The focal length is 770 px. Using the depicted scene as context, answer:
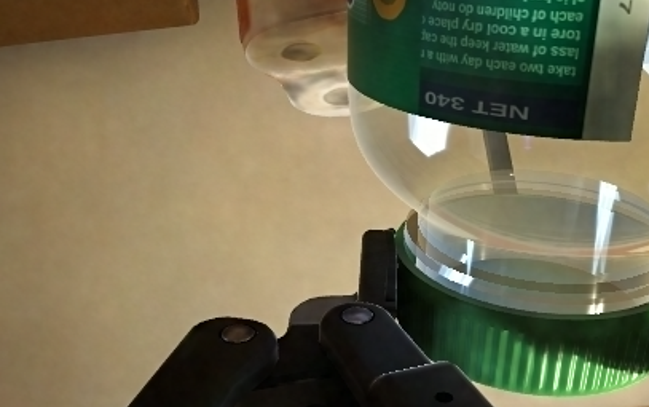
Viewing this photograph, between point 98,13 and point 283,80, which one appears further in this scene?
point 98,13

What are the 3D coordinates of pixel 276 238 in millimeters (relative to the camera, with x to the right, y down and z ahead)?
(-63, 47, 1040)

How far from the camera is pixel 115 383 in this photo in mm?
1001

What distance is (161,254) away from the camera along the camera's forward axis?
3.434ft

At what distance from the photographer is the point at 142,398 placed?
0.342 ft

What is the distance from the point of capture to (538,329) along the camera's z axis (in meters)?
0.129

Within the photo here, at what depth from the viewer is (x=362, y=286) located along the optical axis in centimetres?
14.0

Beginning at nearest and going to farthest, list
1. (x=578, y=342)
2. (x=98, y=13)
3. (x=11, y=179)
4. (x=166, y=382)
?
(x=166, y=382)
(x=578, y=342)
(x=98, y=13)
(x=11, y=179)

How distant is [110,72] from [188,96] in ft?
0.393

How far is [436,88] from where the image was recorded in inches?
4.52

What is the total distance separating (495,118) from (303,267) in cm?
92.1

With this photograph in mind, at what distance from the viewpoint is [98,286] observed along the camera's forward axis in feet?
3.415

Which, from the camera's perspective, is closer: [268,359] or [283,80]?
[268,359]

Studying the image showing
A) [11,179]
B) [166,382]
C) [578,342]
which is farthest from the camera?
[11,179]

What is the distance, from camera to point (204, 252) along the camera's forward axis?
104.2cm

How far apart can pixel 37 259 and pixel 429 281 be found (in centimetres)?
100.4

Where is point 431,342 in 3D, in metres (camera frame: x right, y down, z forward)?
(0.020, 0.026, 0.144)

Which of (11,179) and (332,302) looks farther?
(11,179)

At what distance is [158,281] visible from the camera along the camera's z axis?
103.6 centimetres

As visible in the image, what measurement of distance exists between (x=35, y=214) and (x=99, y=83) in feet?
0.671

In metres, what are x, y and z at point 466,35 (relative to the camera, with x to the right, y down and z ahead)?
(0.020, -0.024, 0.109)

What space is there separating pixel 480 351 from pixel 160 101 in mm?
1025

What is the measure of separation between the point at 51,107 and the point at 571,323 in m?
1.093
